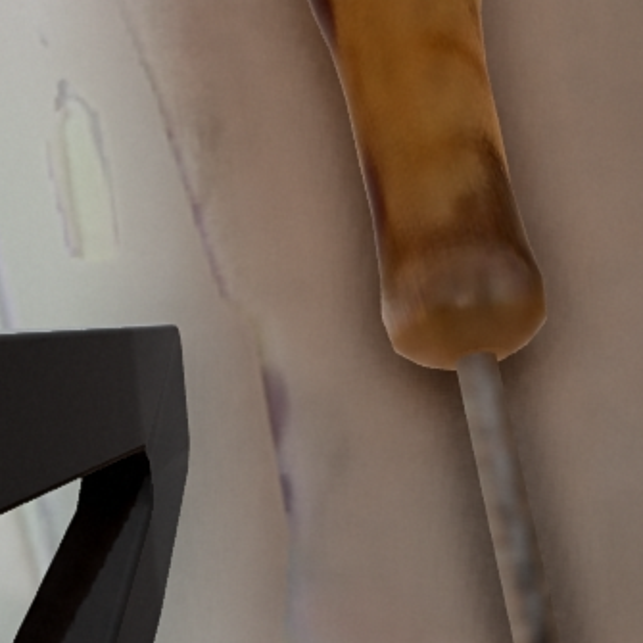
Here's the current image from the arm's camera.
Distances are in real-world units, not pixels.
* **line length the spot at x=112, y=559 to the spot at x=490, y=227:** 5.6 cm
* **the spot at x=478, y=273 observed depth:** 10.8 cm
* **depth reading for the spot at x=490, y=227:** 11.1 cm
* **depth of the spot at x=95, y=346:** 6.8 cm
